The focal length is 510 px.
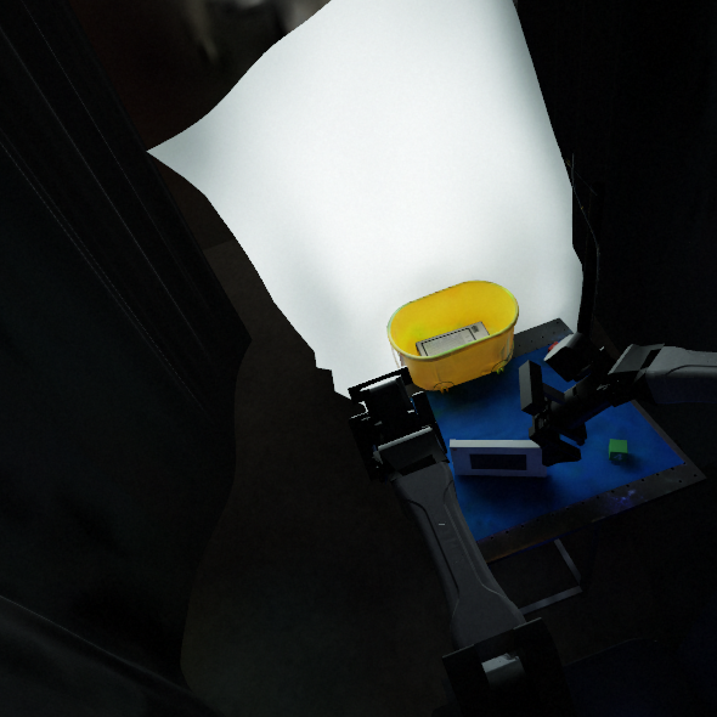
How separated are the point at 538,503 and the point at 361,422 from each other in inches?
16.53

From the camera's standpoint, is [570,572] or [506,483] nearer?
[506,483]

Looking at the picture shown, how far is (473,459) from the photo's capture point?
98.7 centimetres

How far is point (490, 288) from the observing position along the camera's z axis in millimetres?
1223

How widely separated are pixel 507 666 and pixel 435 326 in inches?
36.09

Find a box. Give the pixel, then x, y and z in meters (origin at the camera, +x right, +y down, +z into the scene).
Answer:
(473, 458), at (0.223, 0.194, 0.984)

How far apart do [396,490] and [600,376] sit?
389 millimetres

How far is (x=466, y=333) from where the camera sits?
4.124ft

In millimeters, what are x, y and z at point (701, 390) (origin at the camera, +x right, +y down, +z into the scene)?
(430, 40, 633)

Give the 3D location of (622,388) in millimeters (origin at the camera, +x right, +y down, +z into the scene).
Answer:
(366, 41, 702)

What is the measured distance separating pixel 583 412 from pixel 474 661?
1.611ft

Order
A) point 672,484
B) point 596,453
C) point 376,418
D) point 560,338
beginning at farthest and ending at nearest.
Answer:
point 560,338
point 596,453
point 672,484
point 376,418

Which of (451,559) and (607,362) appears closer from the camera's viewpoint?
(451,559)

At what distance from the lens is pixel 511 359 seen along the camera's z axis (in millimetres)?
1220

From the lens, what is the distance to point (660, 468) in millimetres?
944

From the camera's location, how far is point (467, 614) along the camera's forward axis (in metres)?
0.44

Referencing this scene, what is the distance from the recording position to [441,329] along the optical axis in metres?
1.31

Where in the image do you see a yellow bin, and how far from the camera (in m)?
(474, 355), 1.124 m

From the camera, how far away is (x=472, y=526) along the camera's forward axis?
0.95 meters
